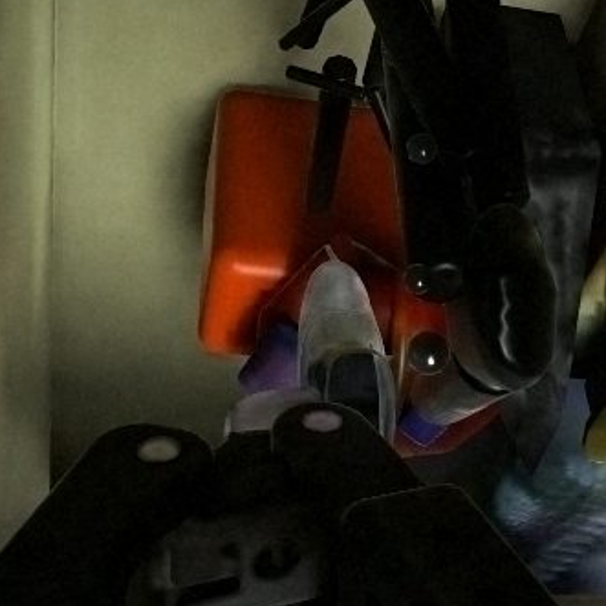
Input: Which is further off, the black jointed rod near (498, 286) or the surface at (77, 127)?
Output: Farther: the surface at (77, 127)
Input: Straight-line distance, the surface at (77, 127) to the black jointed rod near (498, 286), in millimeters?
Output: Roughly 312 mm in a straight line.
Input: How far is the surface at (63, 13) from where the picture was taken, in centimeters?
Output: Somewhere near 40.3 cm.
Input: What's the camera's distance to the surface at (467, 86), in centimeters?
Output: Its depth is about 19.1 cm.
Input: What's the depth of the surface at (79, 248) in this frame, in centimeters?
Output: Estimated at 49.9 cm.
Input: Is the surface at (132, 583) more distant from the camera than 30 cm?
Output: Nope.
